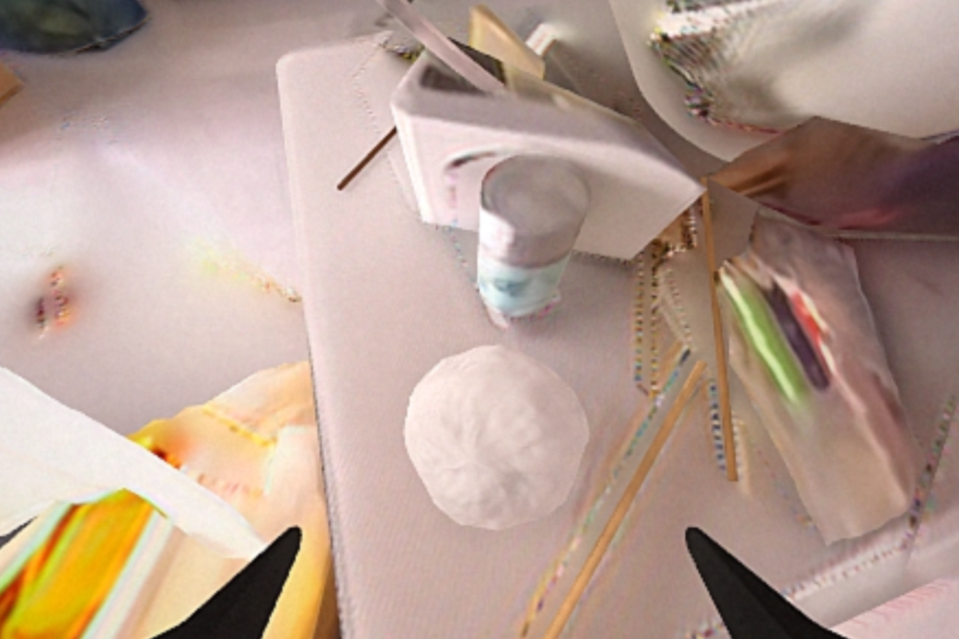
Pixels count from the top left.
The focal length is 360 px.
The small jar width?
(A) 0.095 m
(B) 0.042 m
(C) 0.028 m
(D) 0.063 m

B

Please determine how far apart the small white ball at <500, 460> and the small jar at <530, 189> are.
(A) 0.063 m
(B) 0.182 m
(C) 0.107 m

C

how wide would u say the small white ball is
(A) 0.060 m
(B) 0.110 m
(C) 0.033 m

A

